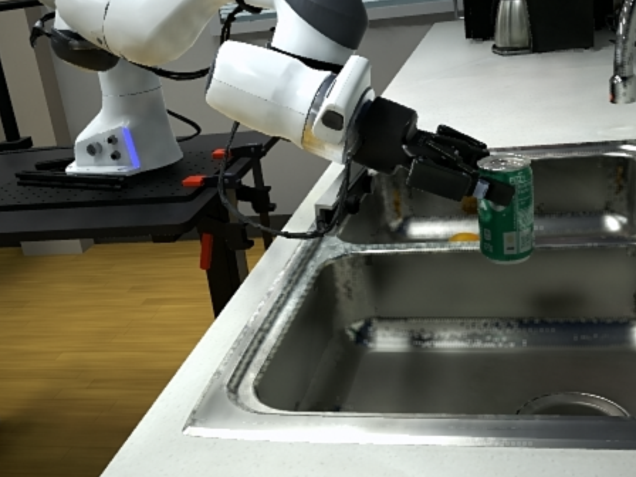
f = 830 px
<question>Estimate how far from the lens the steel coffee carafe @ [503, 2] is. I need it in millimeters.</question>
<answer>2229 mm</answer>
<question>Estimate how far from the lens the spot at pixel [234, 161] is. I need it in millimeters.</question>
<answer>1642 mm</answer>
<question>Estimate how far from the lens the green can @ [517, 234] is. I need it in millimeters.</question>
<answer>849 mm</answer>
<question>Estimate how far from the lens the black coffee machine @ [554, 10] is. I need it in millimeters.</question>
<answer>2139 mm</answer>
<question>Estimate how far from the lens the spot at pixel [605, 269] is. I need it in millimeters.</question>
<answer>965 mm</answer>
